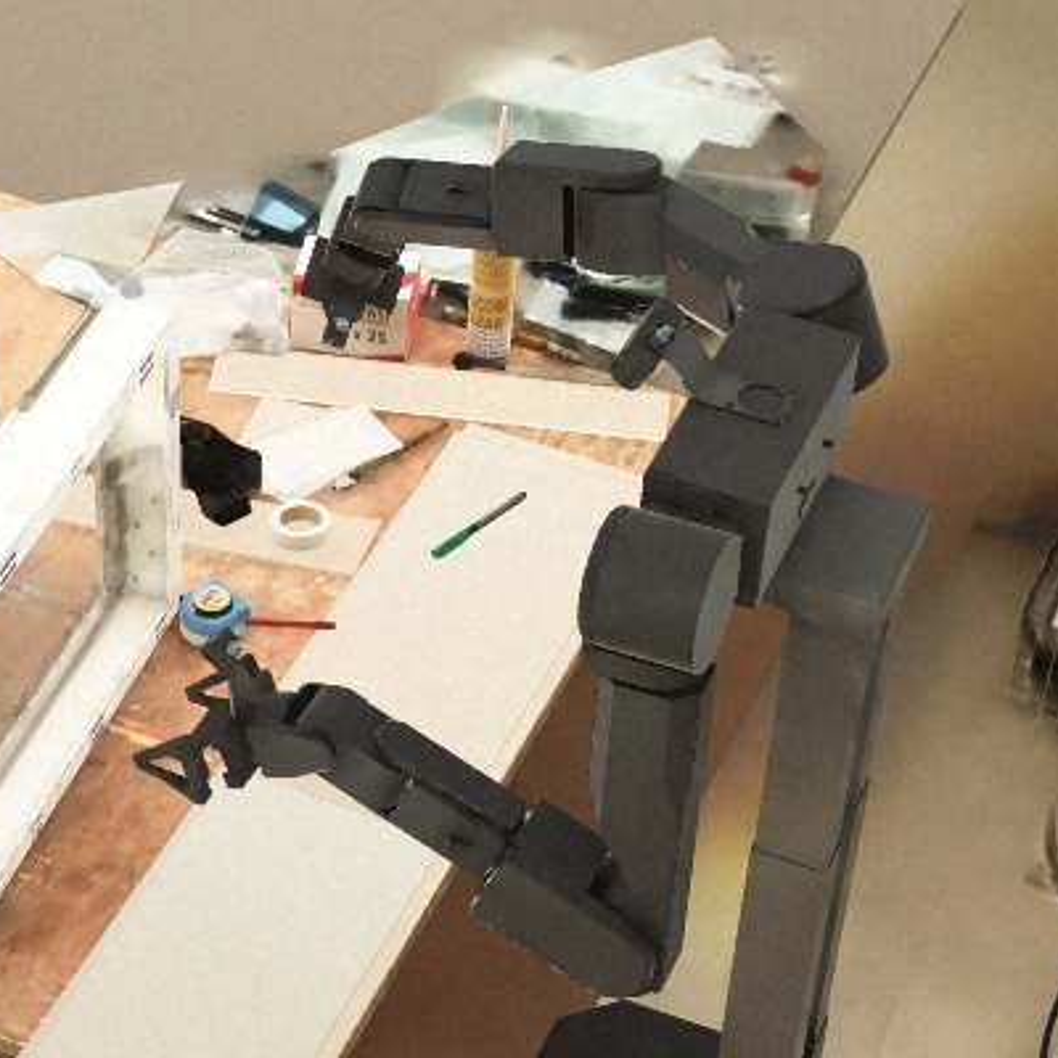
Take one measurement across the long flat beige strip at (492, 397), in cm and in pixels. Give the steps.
Actual span ≈ 49.9 cm
Edges: (214, 367), (668, 417)
Apparent span = √((668 − 214)² + (417 − 367)²) = 457 px
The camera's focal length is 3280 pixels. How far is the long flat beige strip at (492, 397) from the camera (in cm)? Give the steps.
Depth = focal length × actual span ÷ apparent span = 3280 × 49.9 ÷ 457 = 358.1 cm
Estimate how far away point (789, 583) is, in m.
2.83
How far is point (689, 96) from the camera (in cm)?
401.5
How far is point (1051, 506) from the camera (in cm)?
495.0
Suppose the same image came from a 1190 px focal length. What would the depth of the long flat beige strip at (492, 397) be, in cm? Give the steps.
Depth = focal length × actual span ÷ apparent span = 1190 × 49.9 ÷ 457 = 129.9 cm
